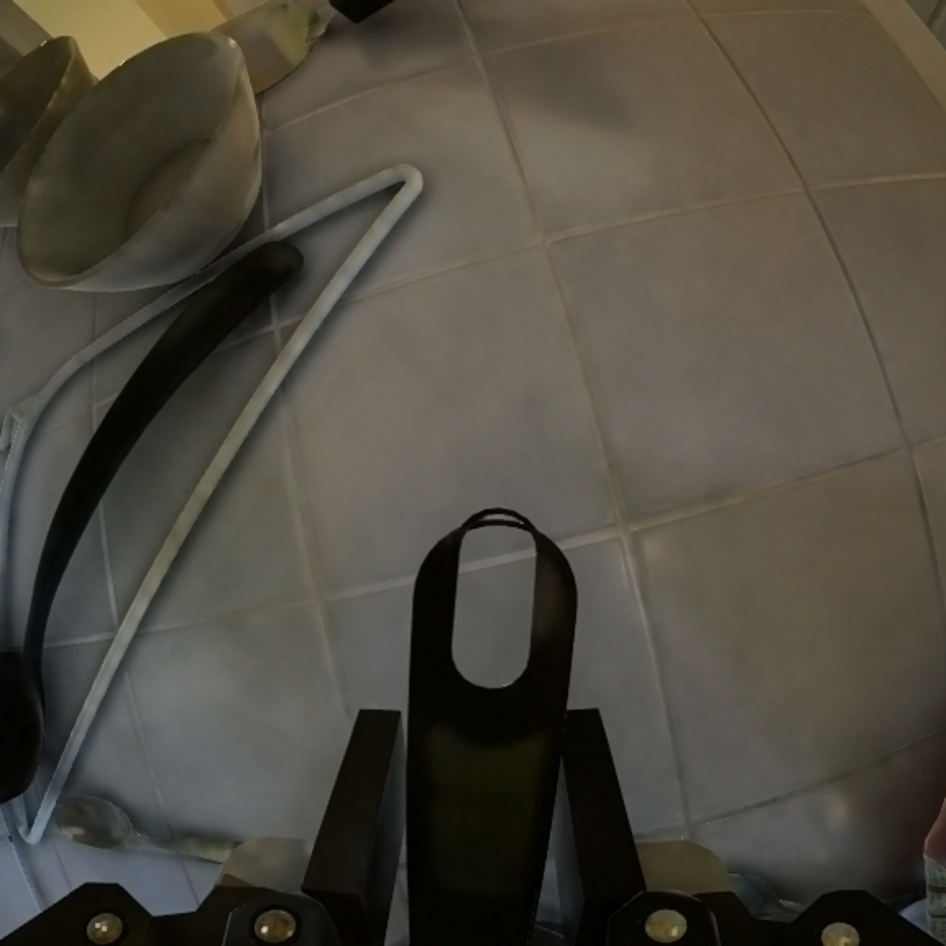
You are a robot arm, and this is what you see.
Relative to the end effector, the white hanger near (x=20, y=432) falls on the left.
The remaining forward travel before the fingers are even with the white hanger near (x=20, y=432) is 16 centimetres.
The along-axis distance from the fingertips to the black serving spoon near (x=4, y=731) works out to 10 centimetres.
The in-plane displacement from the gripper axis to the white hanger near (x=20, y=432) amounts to 25 centimetres to the left and 3 centimetres up.
